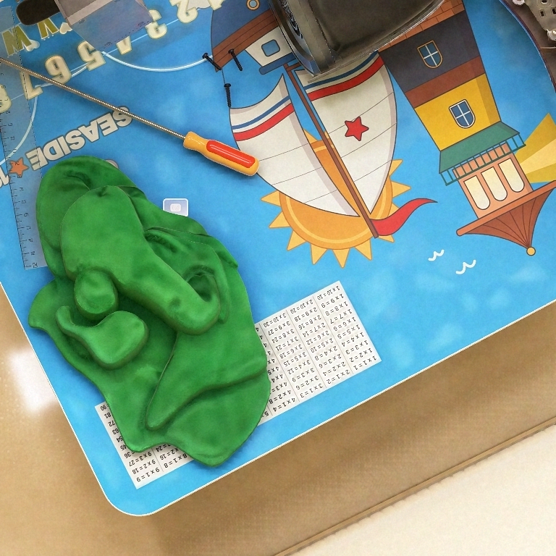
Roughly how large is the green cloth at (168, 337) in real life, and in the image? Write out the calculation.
True size ≈ 24.8 cm
Edge pixels: (41, 179), (248, 437)
Size in the image = √((248 - 41)² + (437 - 179)²) = 331 px
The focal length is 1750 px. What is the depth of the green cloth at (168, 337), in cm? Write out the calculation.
Depth = focal length · true size / size in the image = 1750 · 24.8 / 331 = 131.1 cm
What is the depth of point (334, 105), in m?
1.343
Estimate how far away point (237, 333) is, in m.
1.295
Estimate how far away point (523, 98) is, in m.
1.350
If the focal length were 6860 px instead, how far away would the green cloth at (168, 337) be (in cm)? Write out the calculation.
Depth = focal length · true size / size in the image = 6860 · 24.8 / 331 = 514.0 cm
